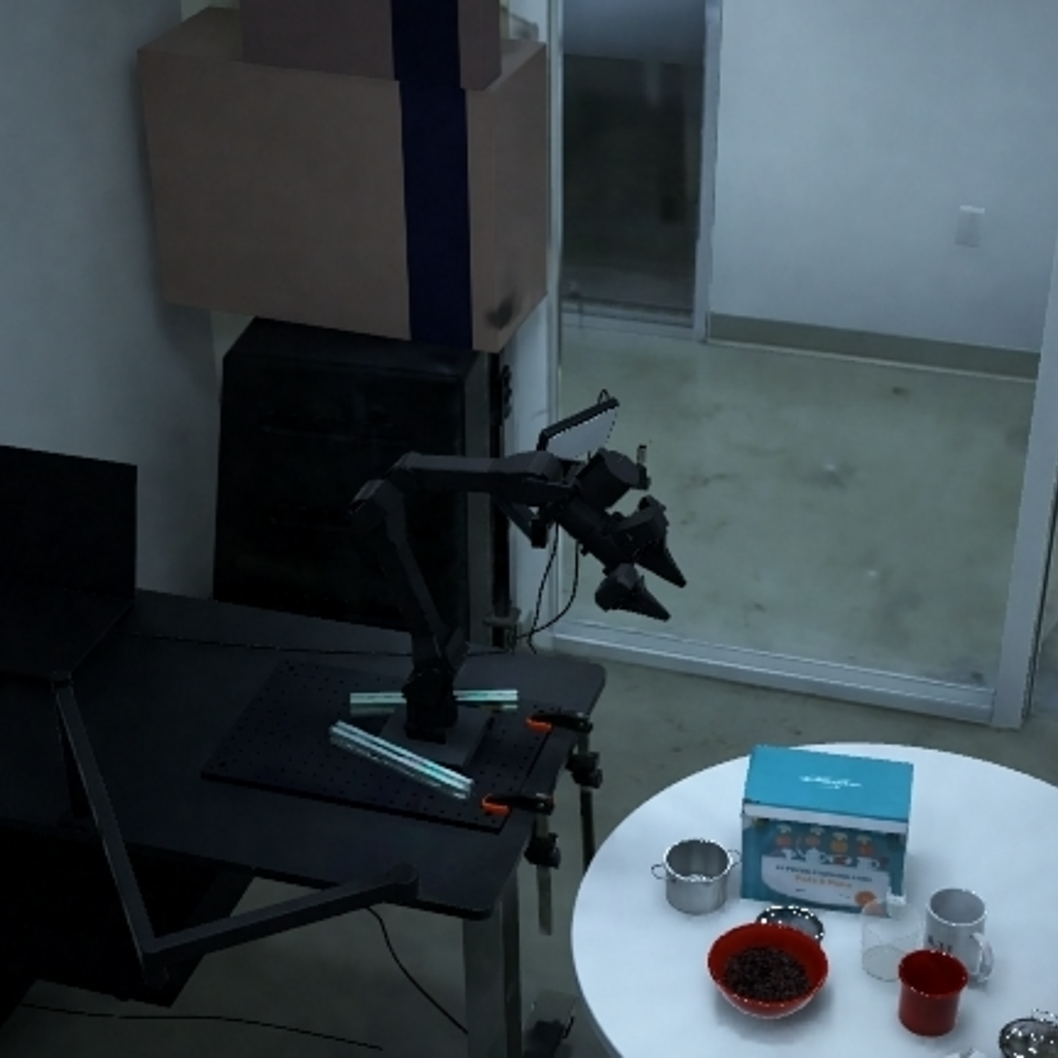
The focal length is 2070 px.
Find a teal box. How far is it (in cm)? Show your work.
Pixel: (833, 855)
Edge pixels: (742, 821), (908, 841)
Span in pixels = sqrt((908 - 742)**2 + (841 - 821)**2) = 167 px
Actual span ~ 23.2 cm
Distance from the camera = focal length * actual span / span in pixels = 2070 * 23.2 / 167 = 287.6 cm
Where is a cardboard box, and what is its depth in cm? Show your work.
Pixel: (329, 219)
Edge pixels: (149, 157), (545, 200)
Span in pixels = sqrt((545 - 149)**2 + (200 - 157)**2) = 398 px
Actual span ~ 78.9 cm
Distance from the camera = focal length * actual span / span in pixels = 2070 * 78.9 / 398 = 410.4 cm
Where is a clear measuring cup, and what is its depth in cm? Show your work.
Pixel: (880, 919)
Edge pixels: (890, 886), (890, 982)
Span in pixels = 982 - 886 = 96 px
Actual span ~ 13.5 cm
Distance from the camera = focal length * actual span / span in pixels = 2070 * 13.5 / 96 = 291.1 cm
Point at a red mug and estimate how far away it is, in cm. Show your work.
Pixel: (931, 1010)
Edge pixels: (929, 1037), (934, 950)
Span in pixels = sqrt((934 - 929)**2 + (1037 - 950)**2) = 87 px
Actual span ~ 11.5 cm
Distance from the camera = focal length * actual span / span in pixels = 2070 * 11.5 / 87 = 273.6 cm
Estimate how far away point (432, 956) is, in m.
3.941
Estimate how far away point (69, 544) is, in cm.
338.6
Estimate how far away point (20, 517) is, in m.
3.399
